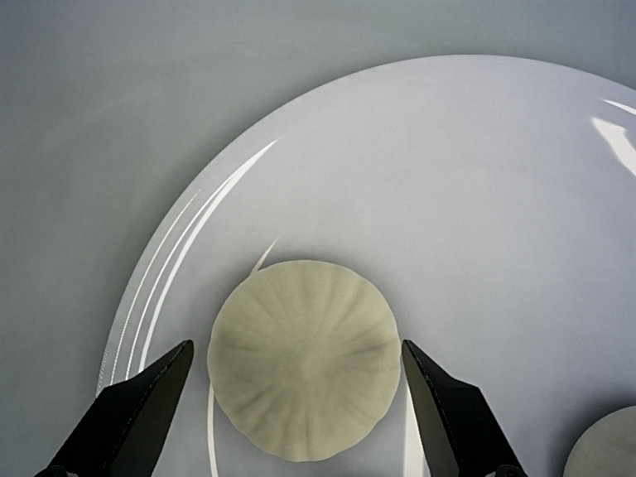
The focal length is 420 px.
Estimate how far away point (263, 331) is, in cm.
14.3
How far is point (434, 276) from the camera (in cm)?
19.1
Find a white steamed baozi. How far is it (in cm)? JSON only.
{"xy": [317, 341], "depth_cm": 13.6}
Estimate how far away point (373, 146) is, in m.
0.20
